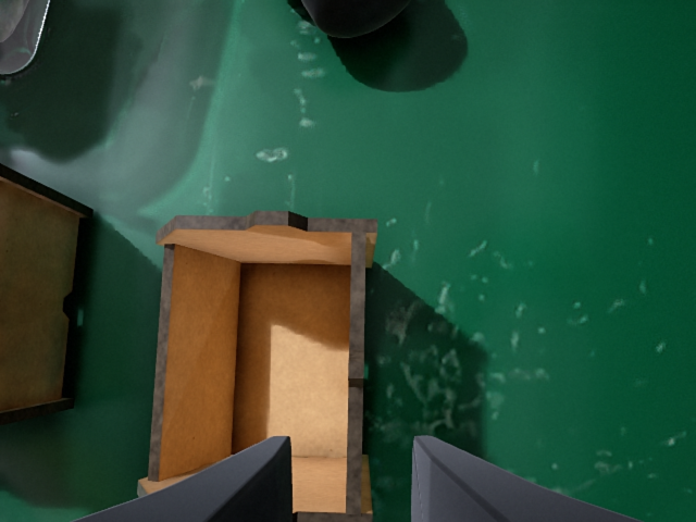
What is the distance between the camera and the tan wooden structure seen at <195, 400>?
13.8 centimetres.

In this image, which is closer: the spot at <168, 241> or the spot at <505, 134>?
The spot at <168, 241>.

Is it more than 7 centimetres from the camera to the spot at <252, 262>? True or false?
True.

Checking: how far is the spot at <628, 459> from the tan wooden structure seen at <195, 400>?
12.0 centimetres.

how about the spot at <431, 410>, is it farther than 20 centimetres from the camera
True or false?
False.

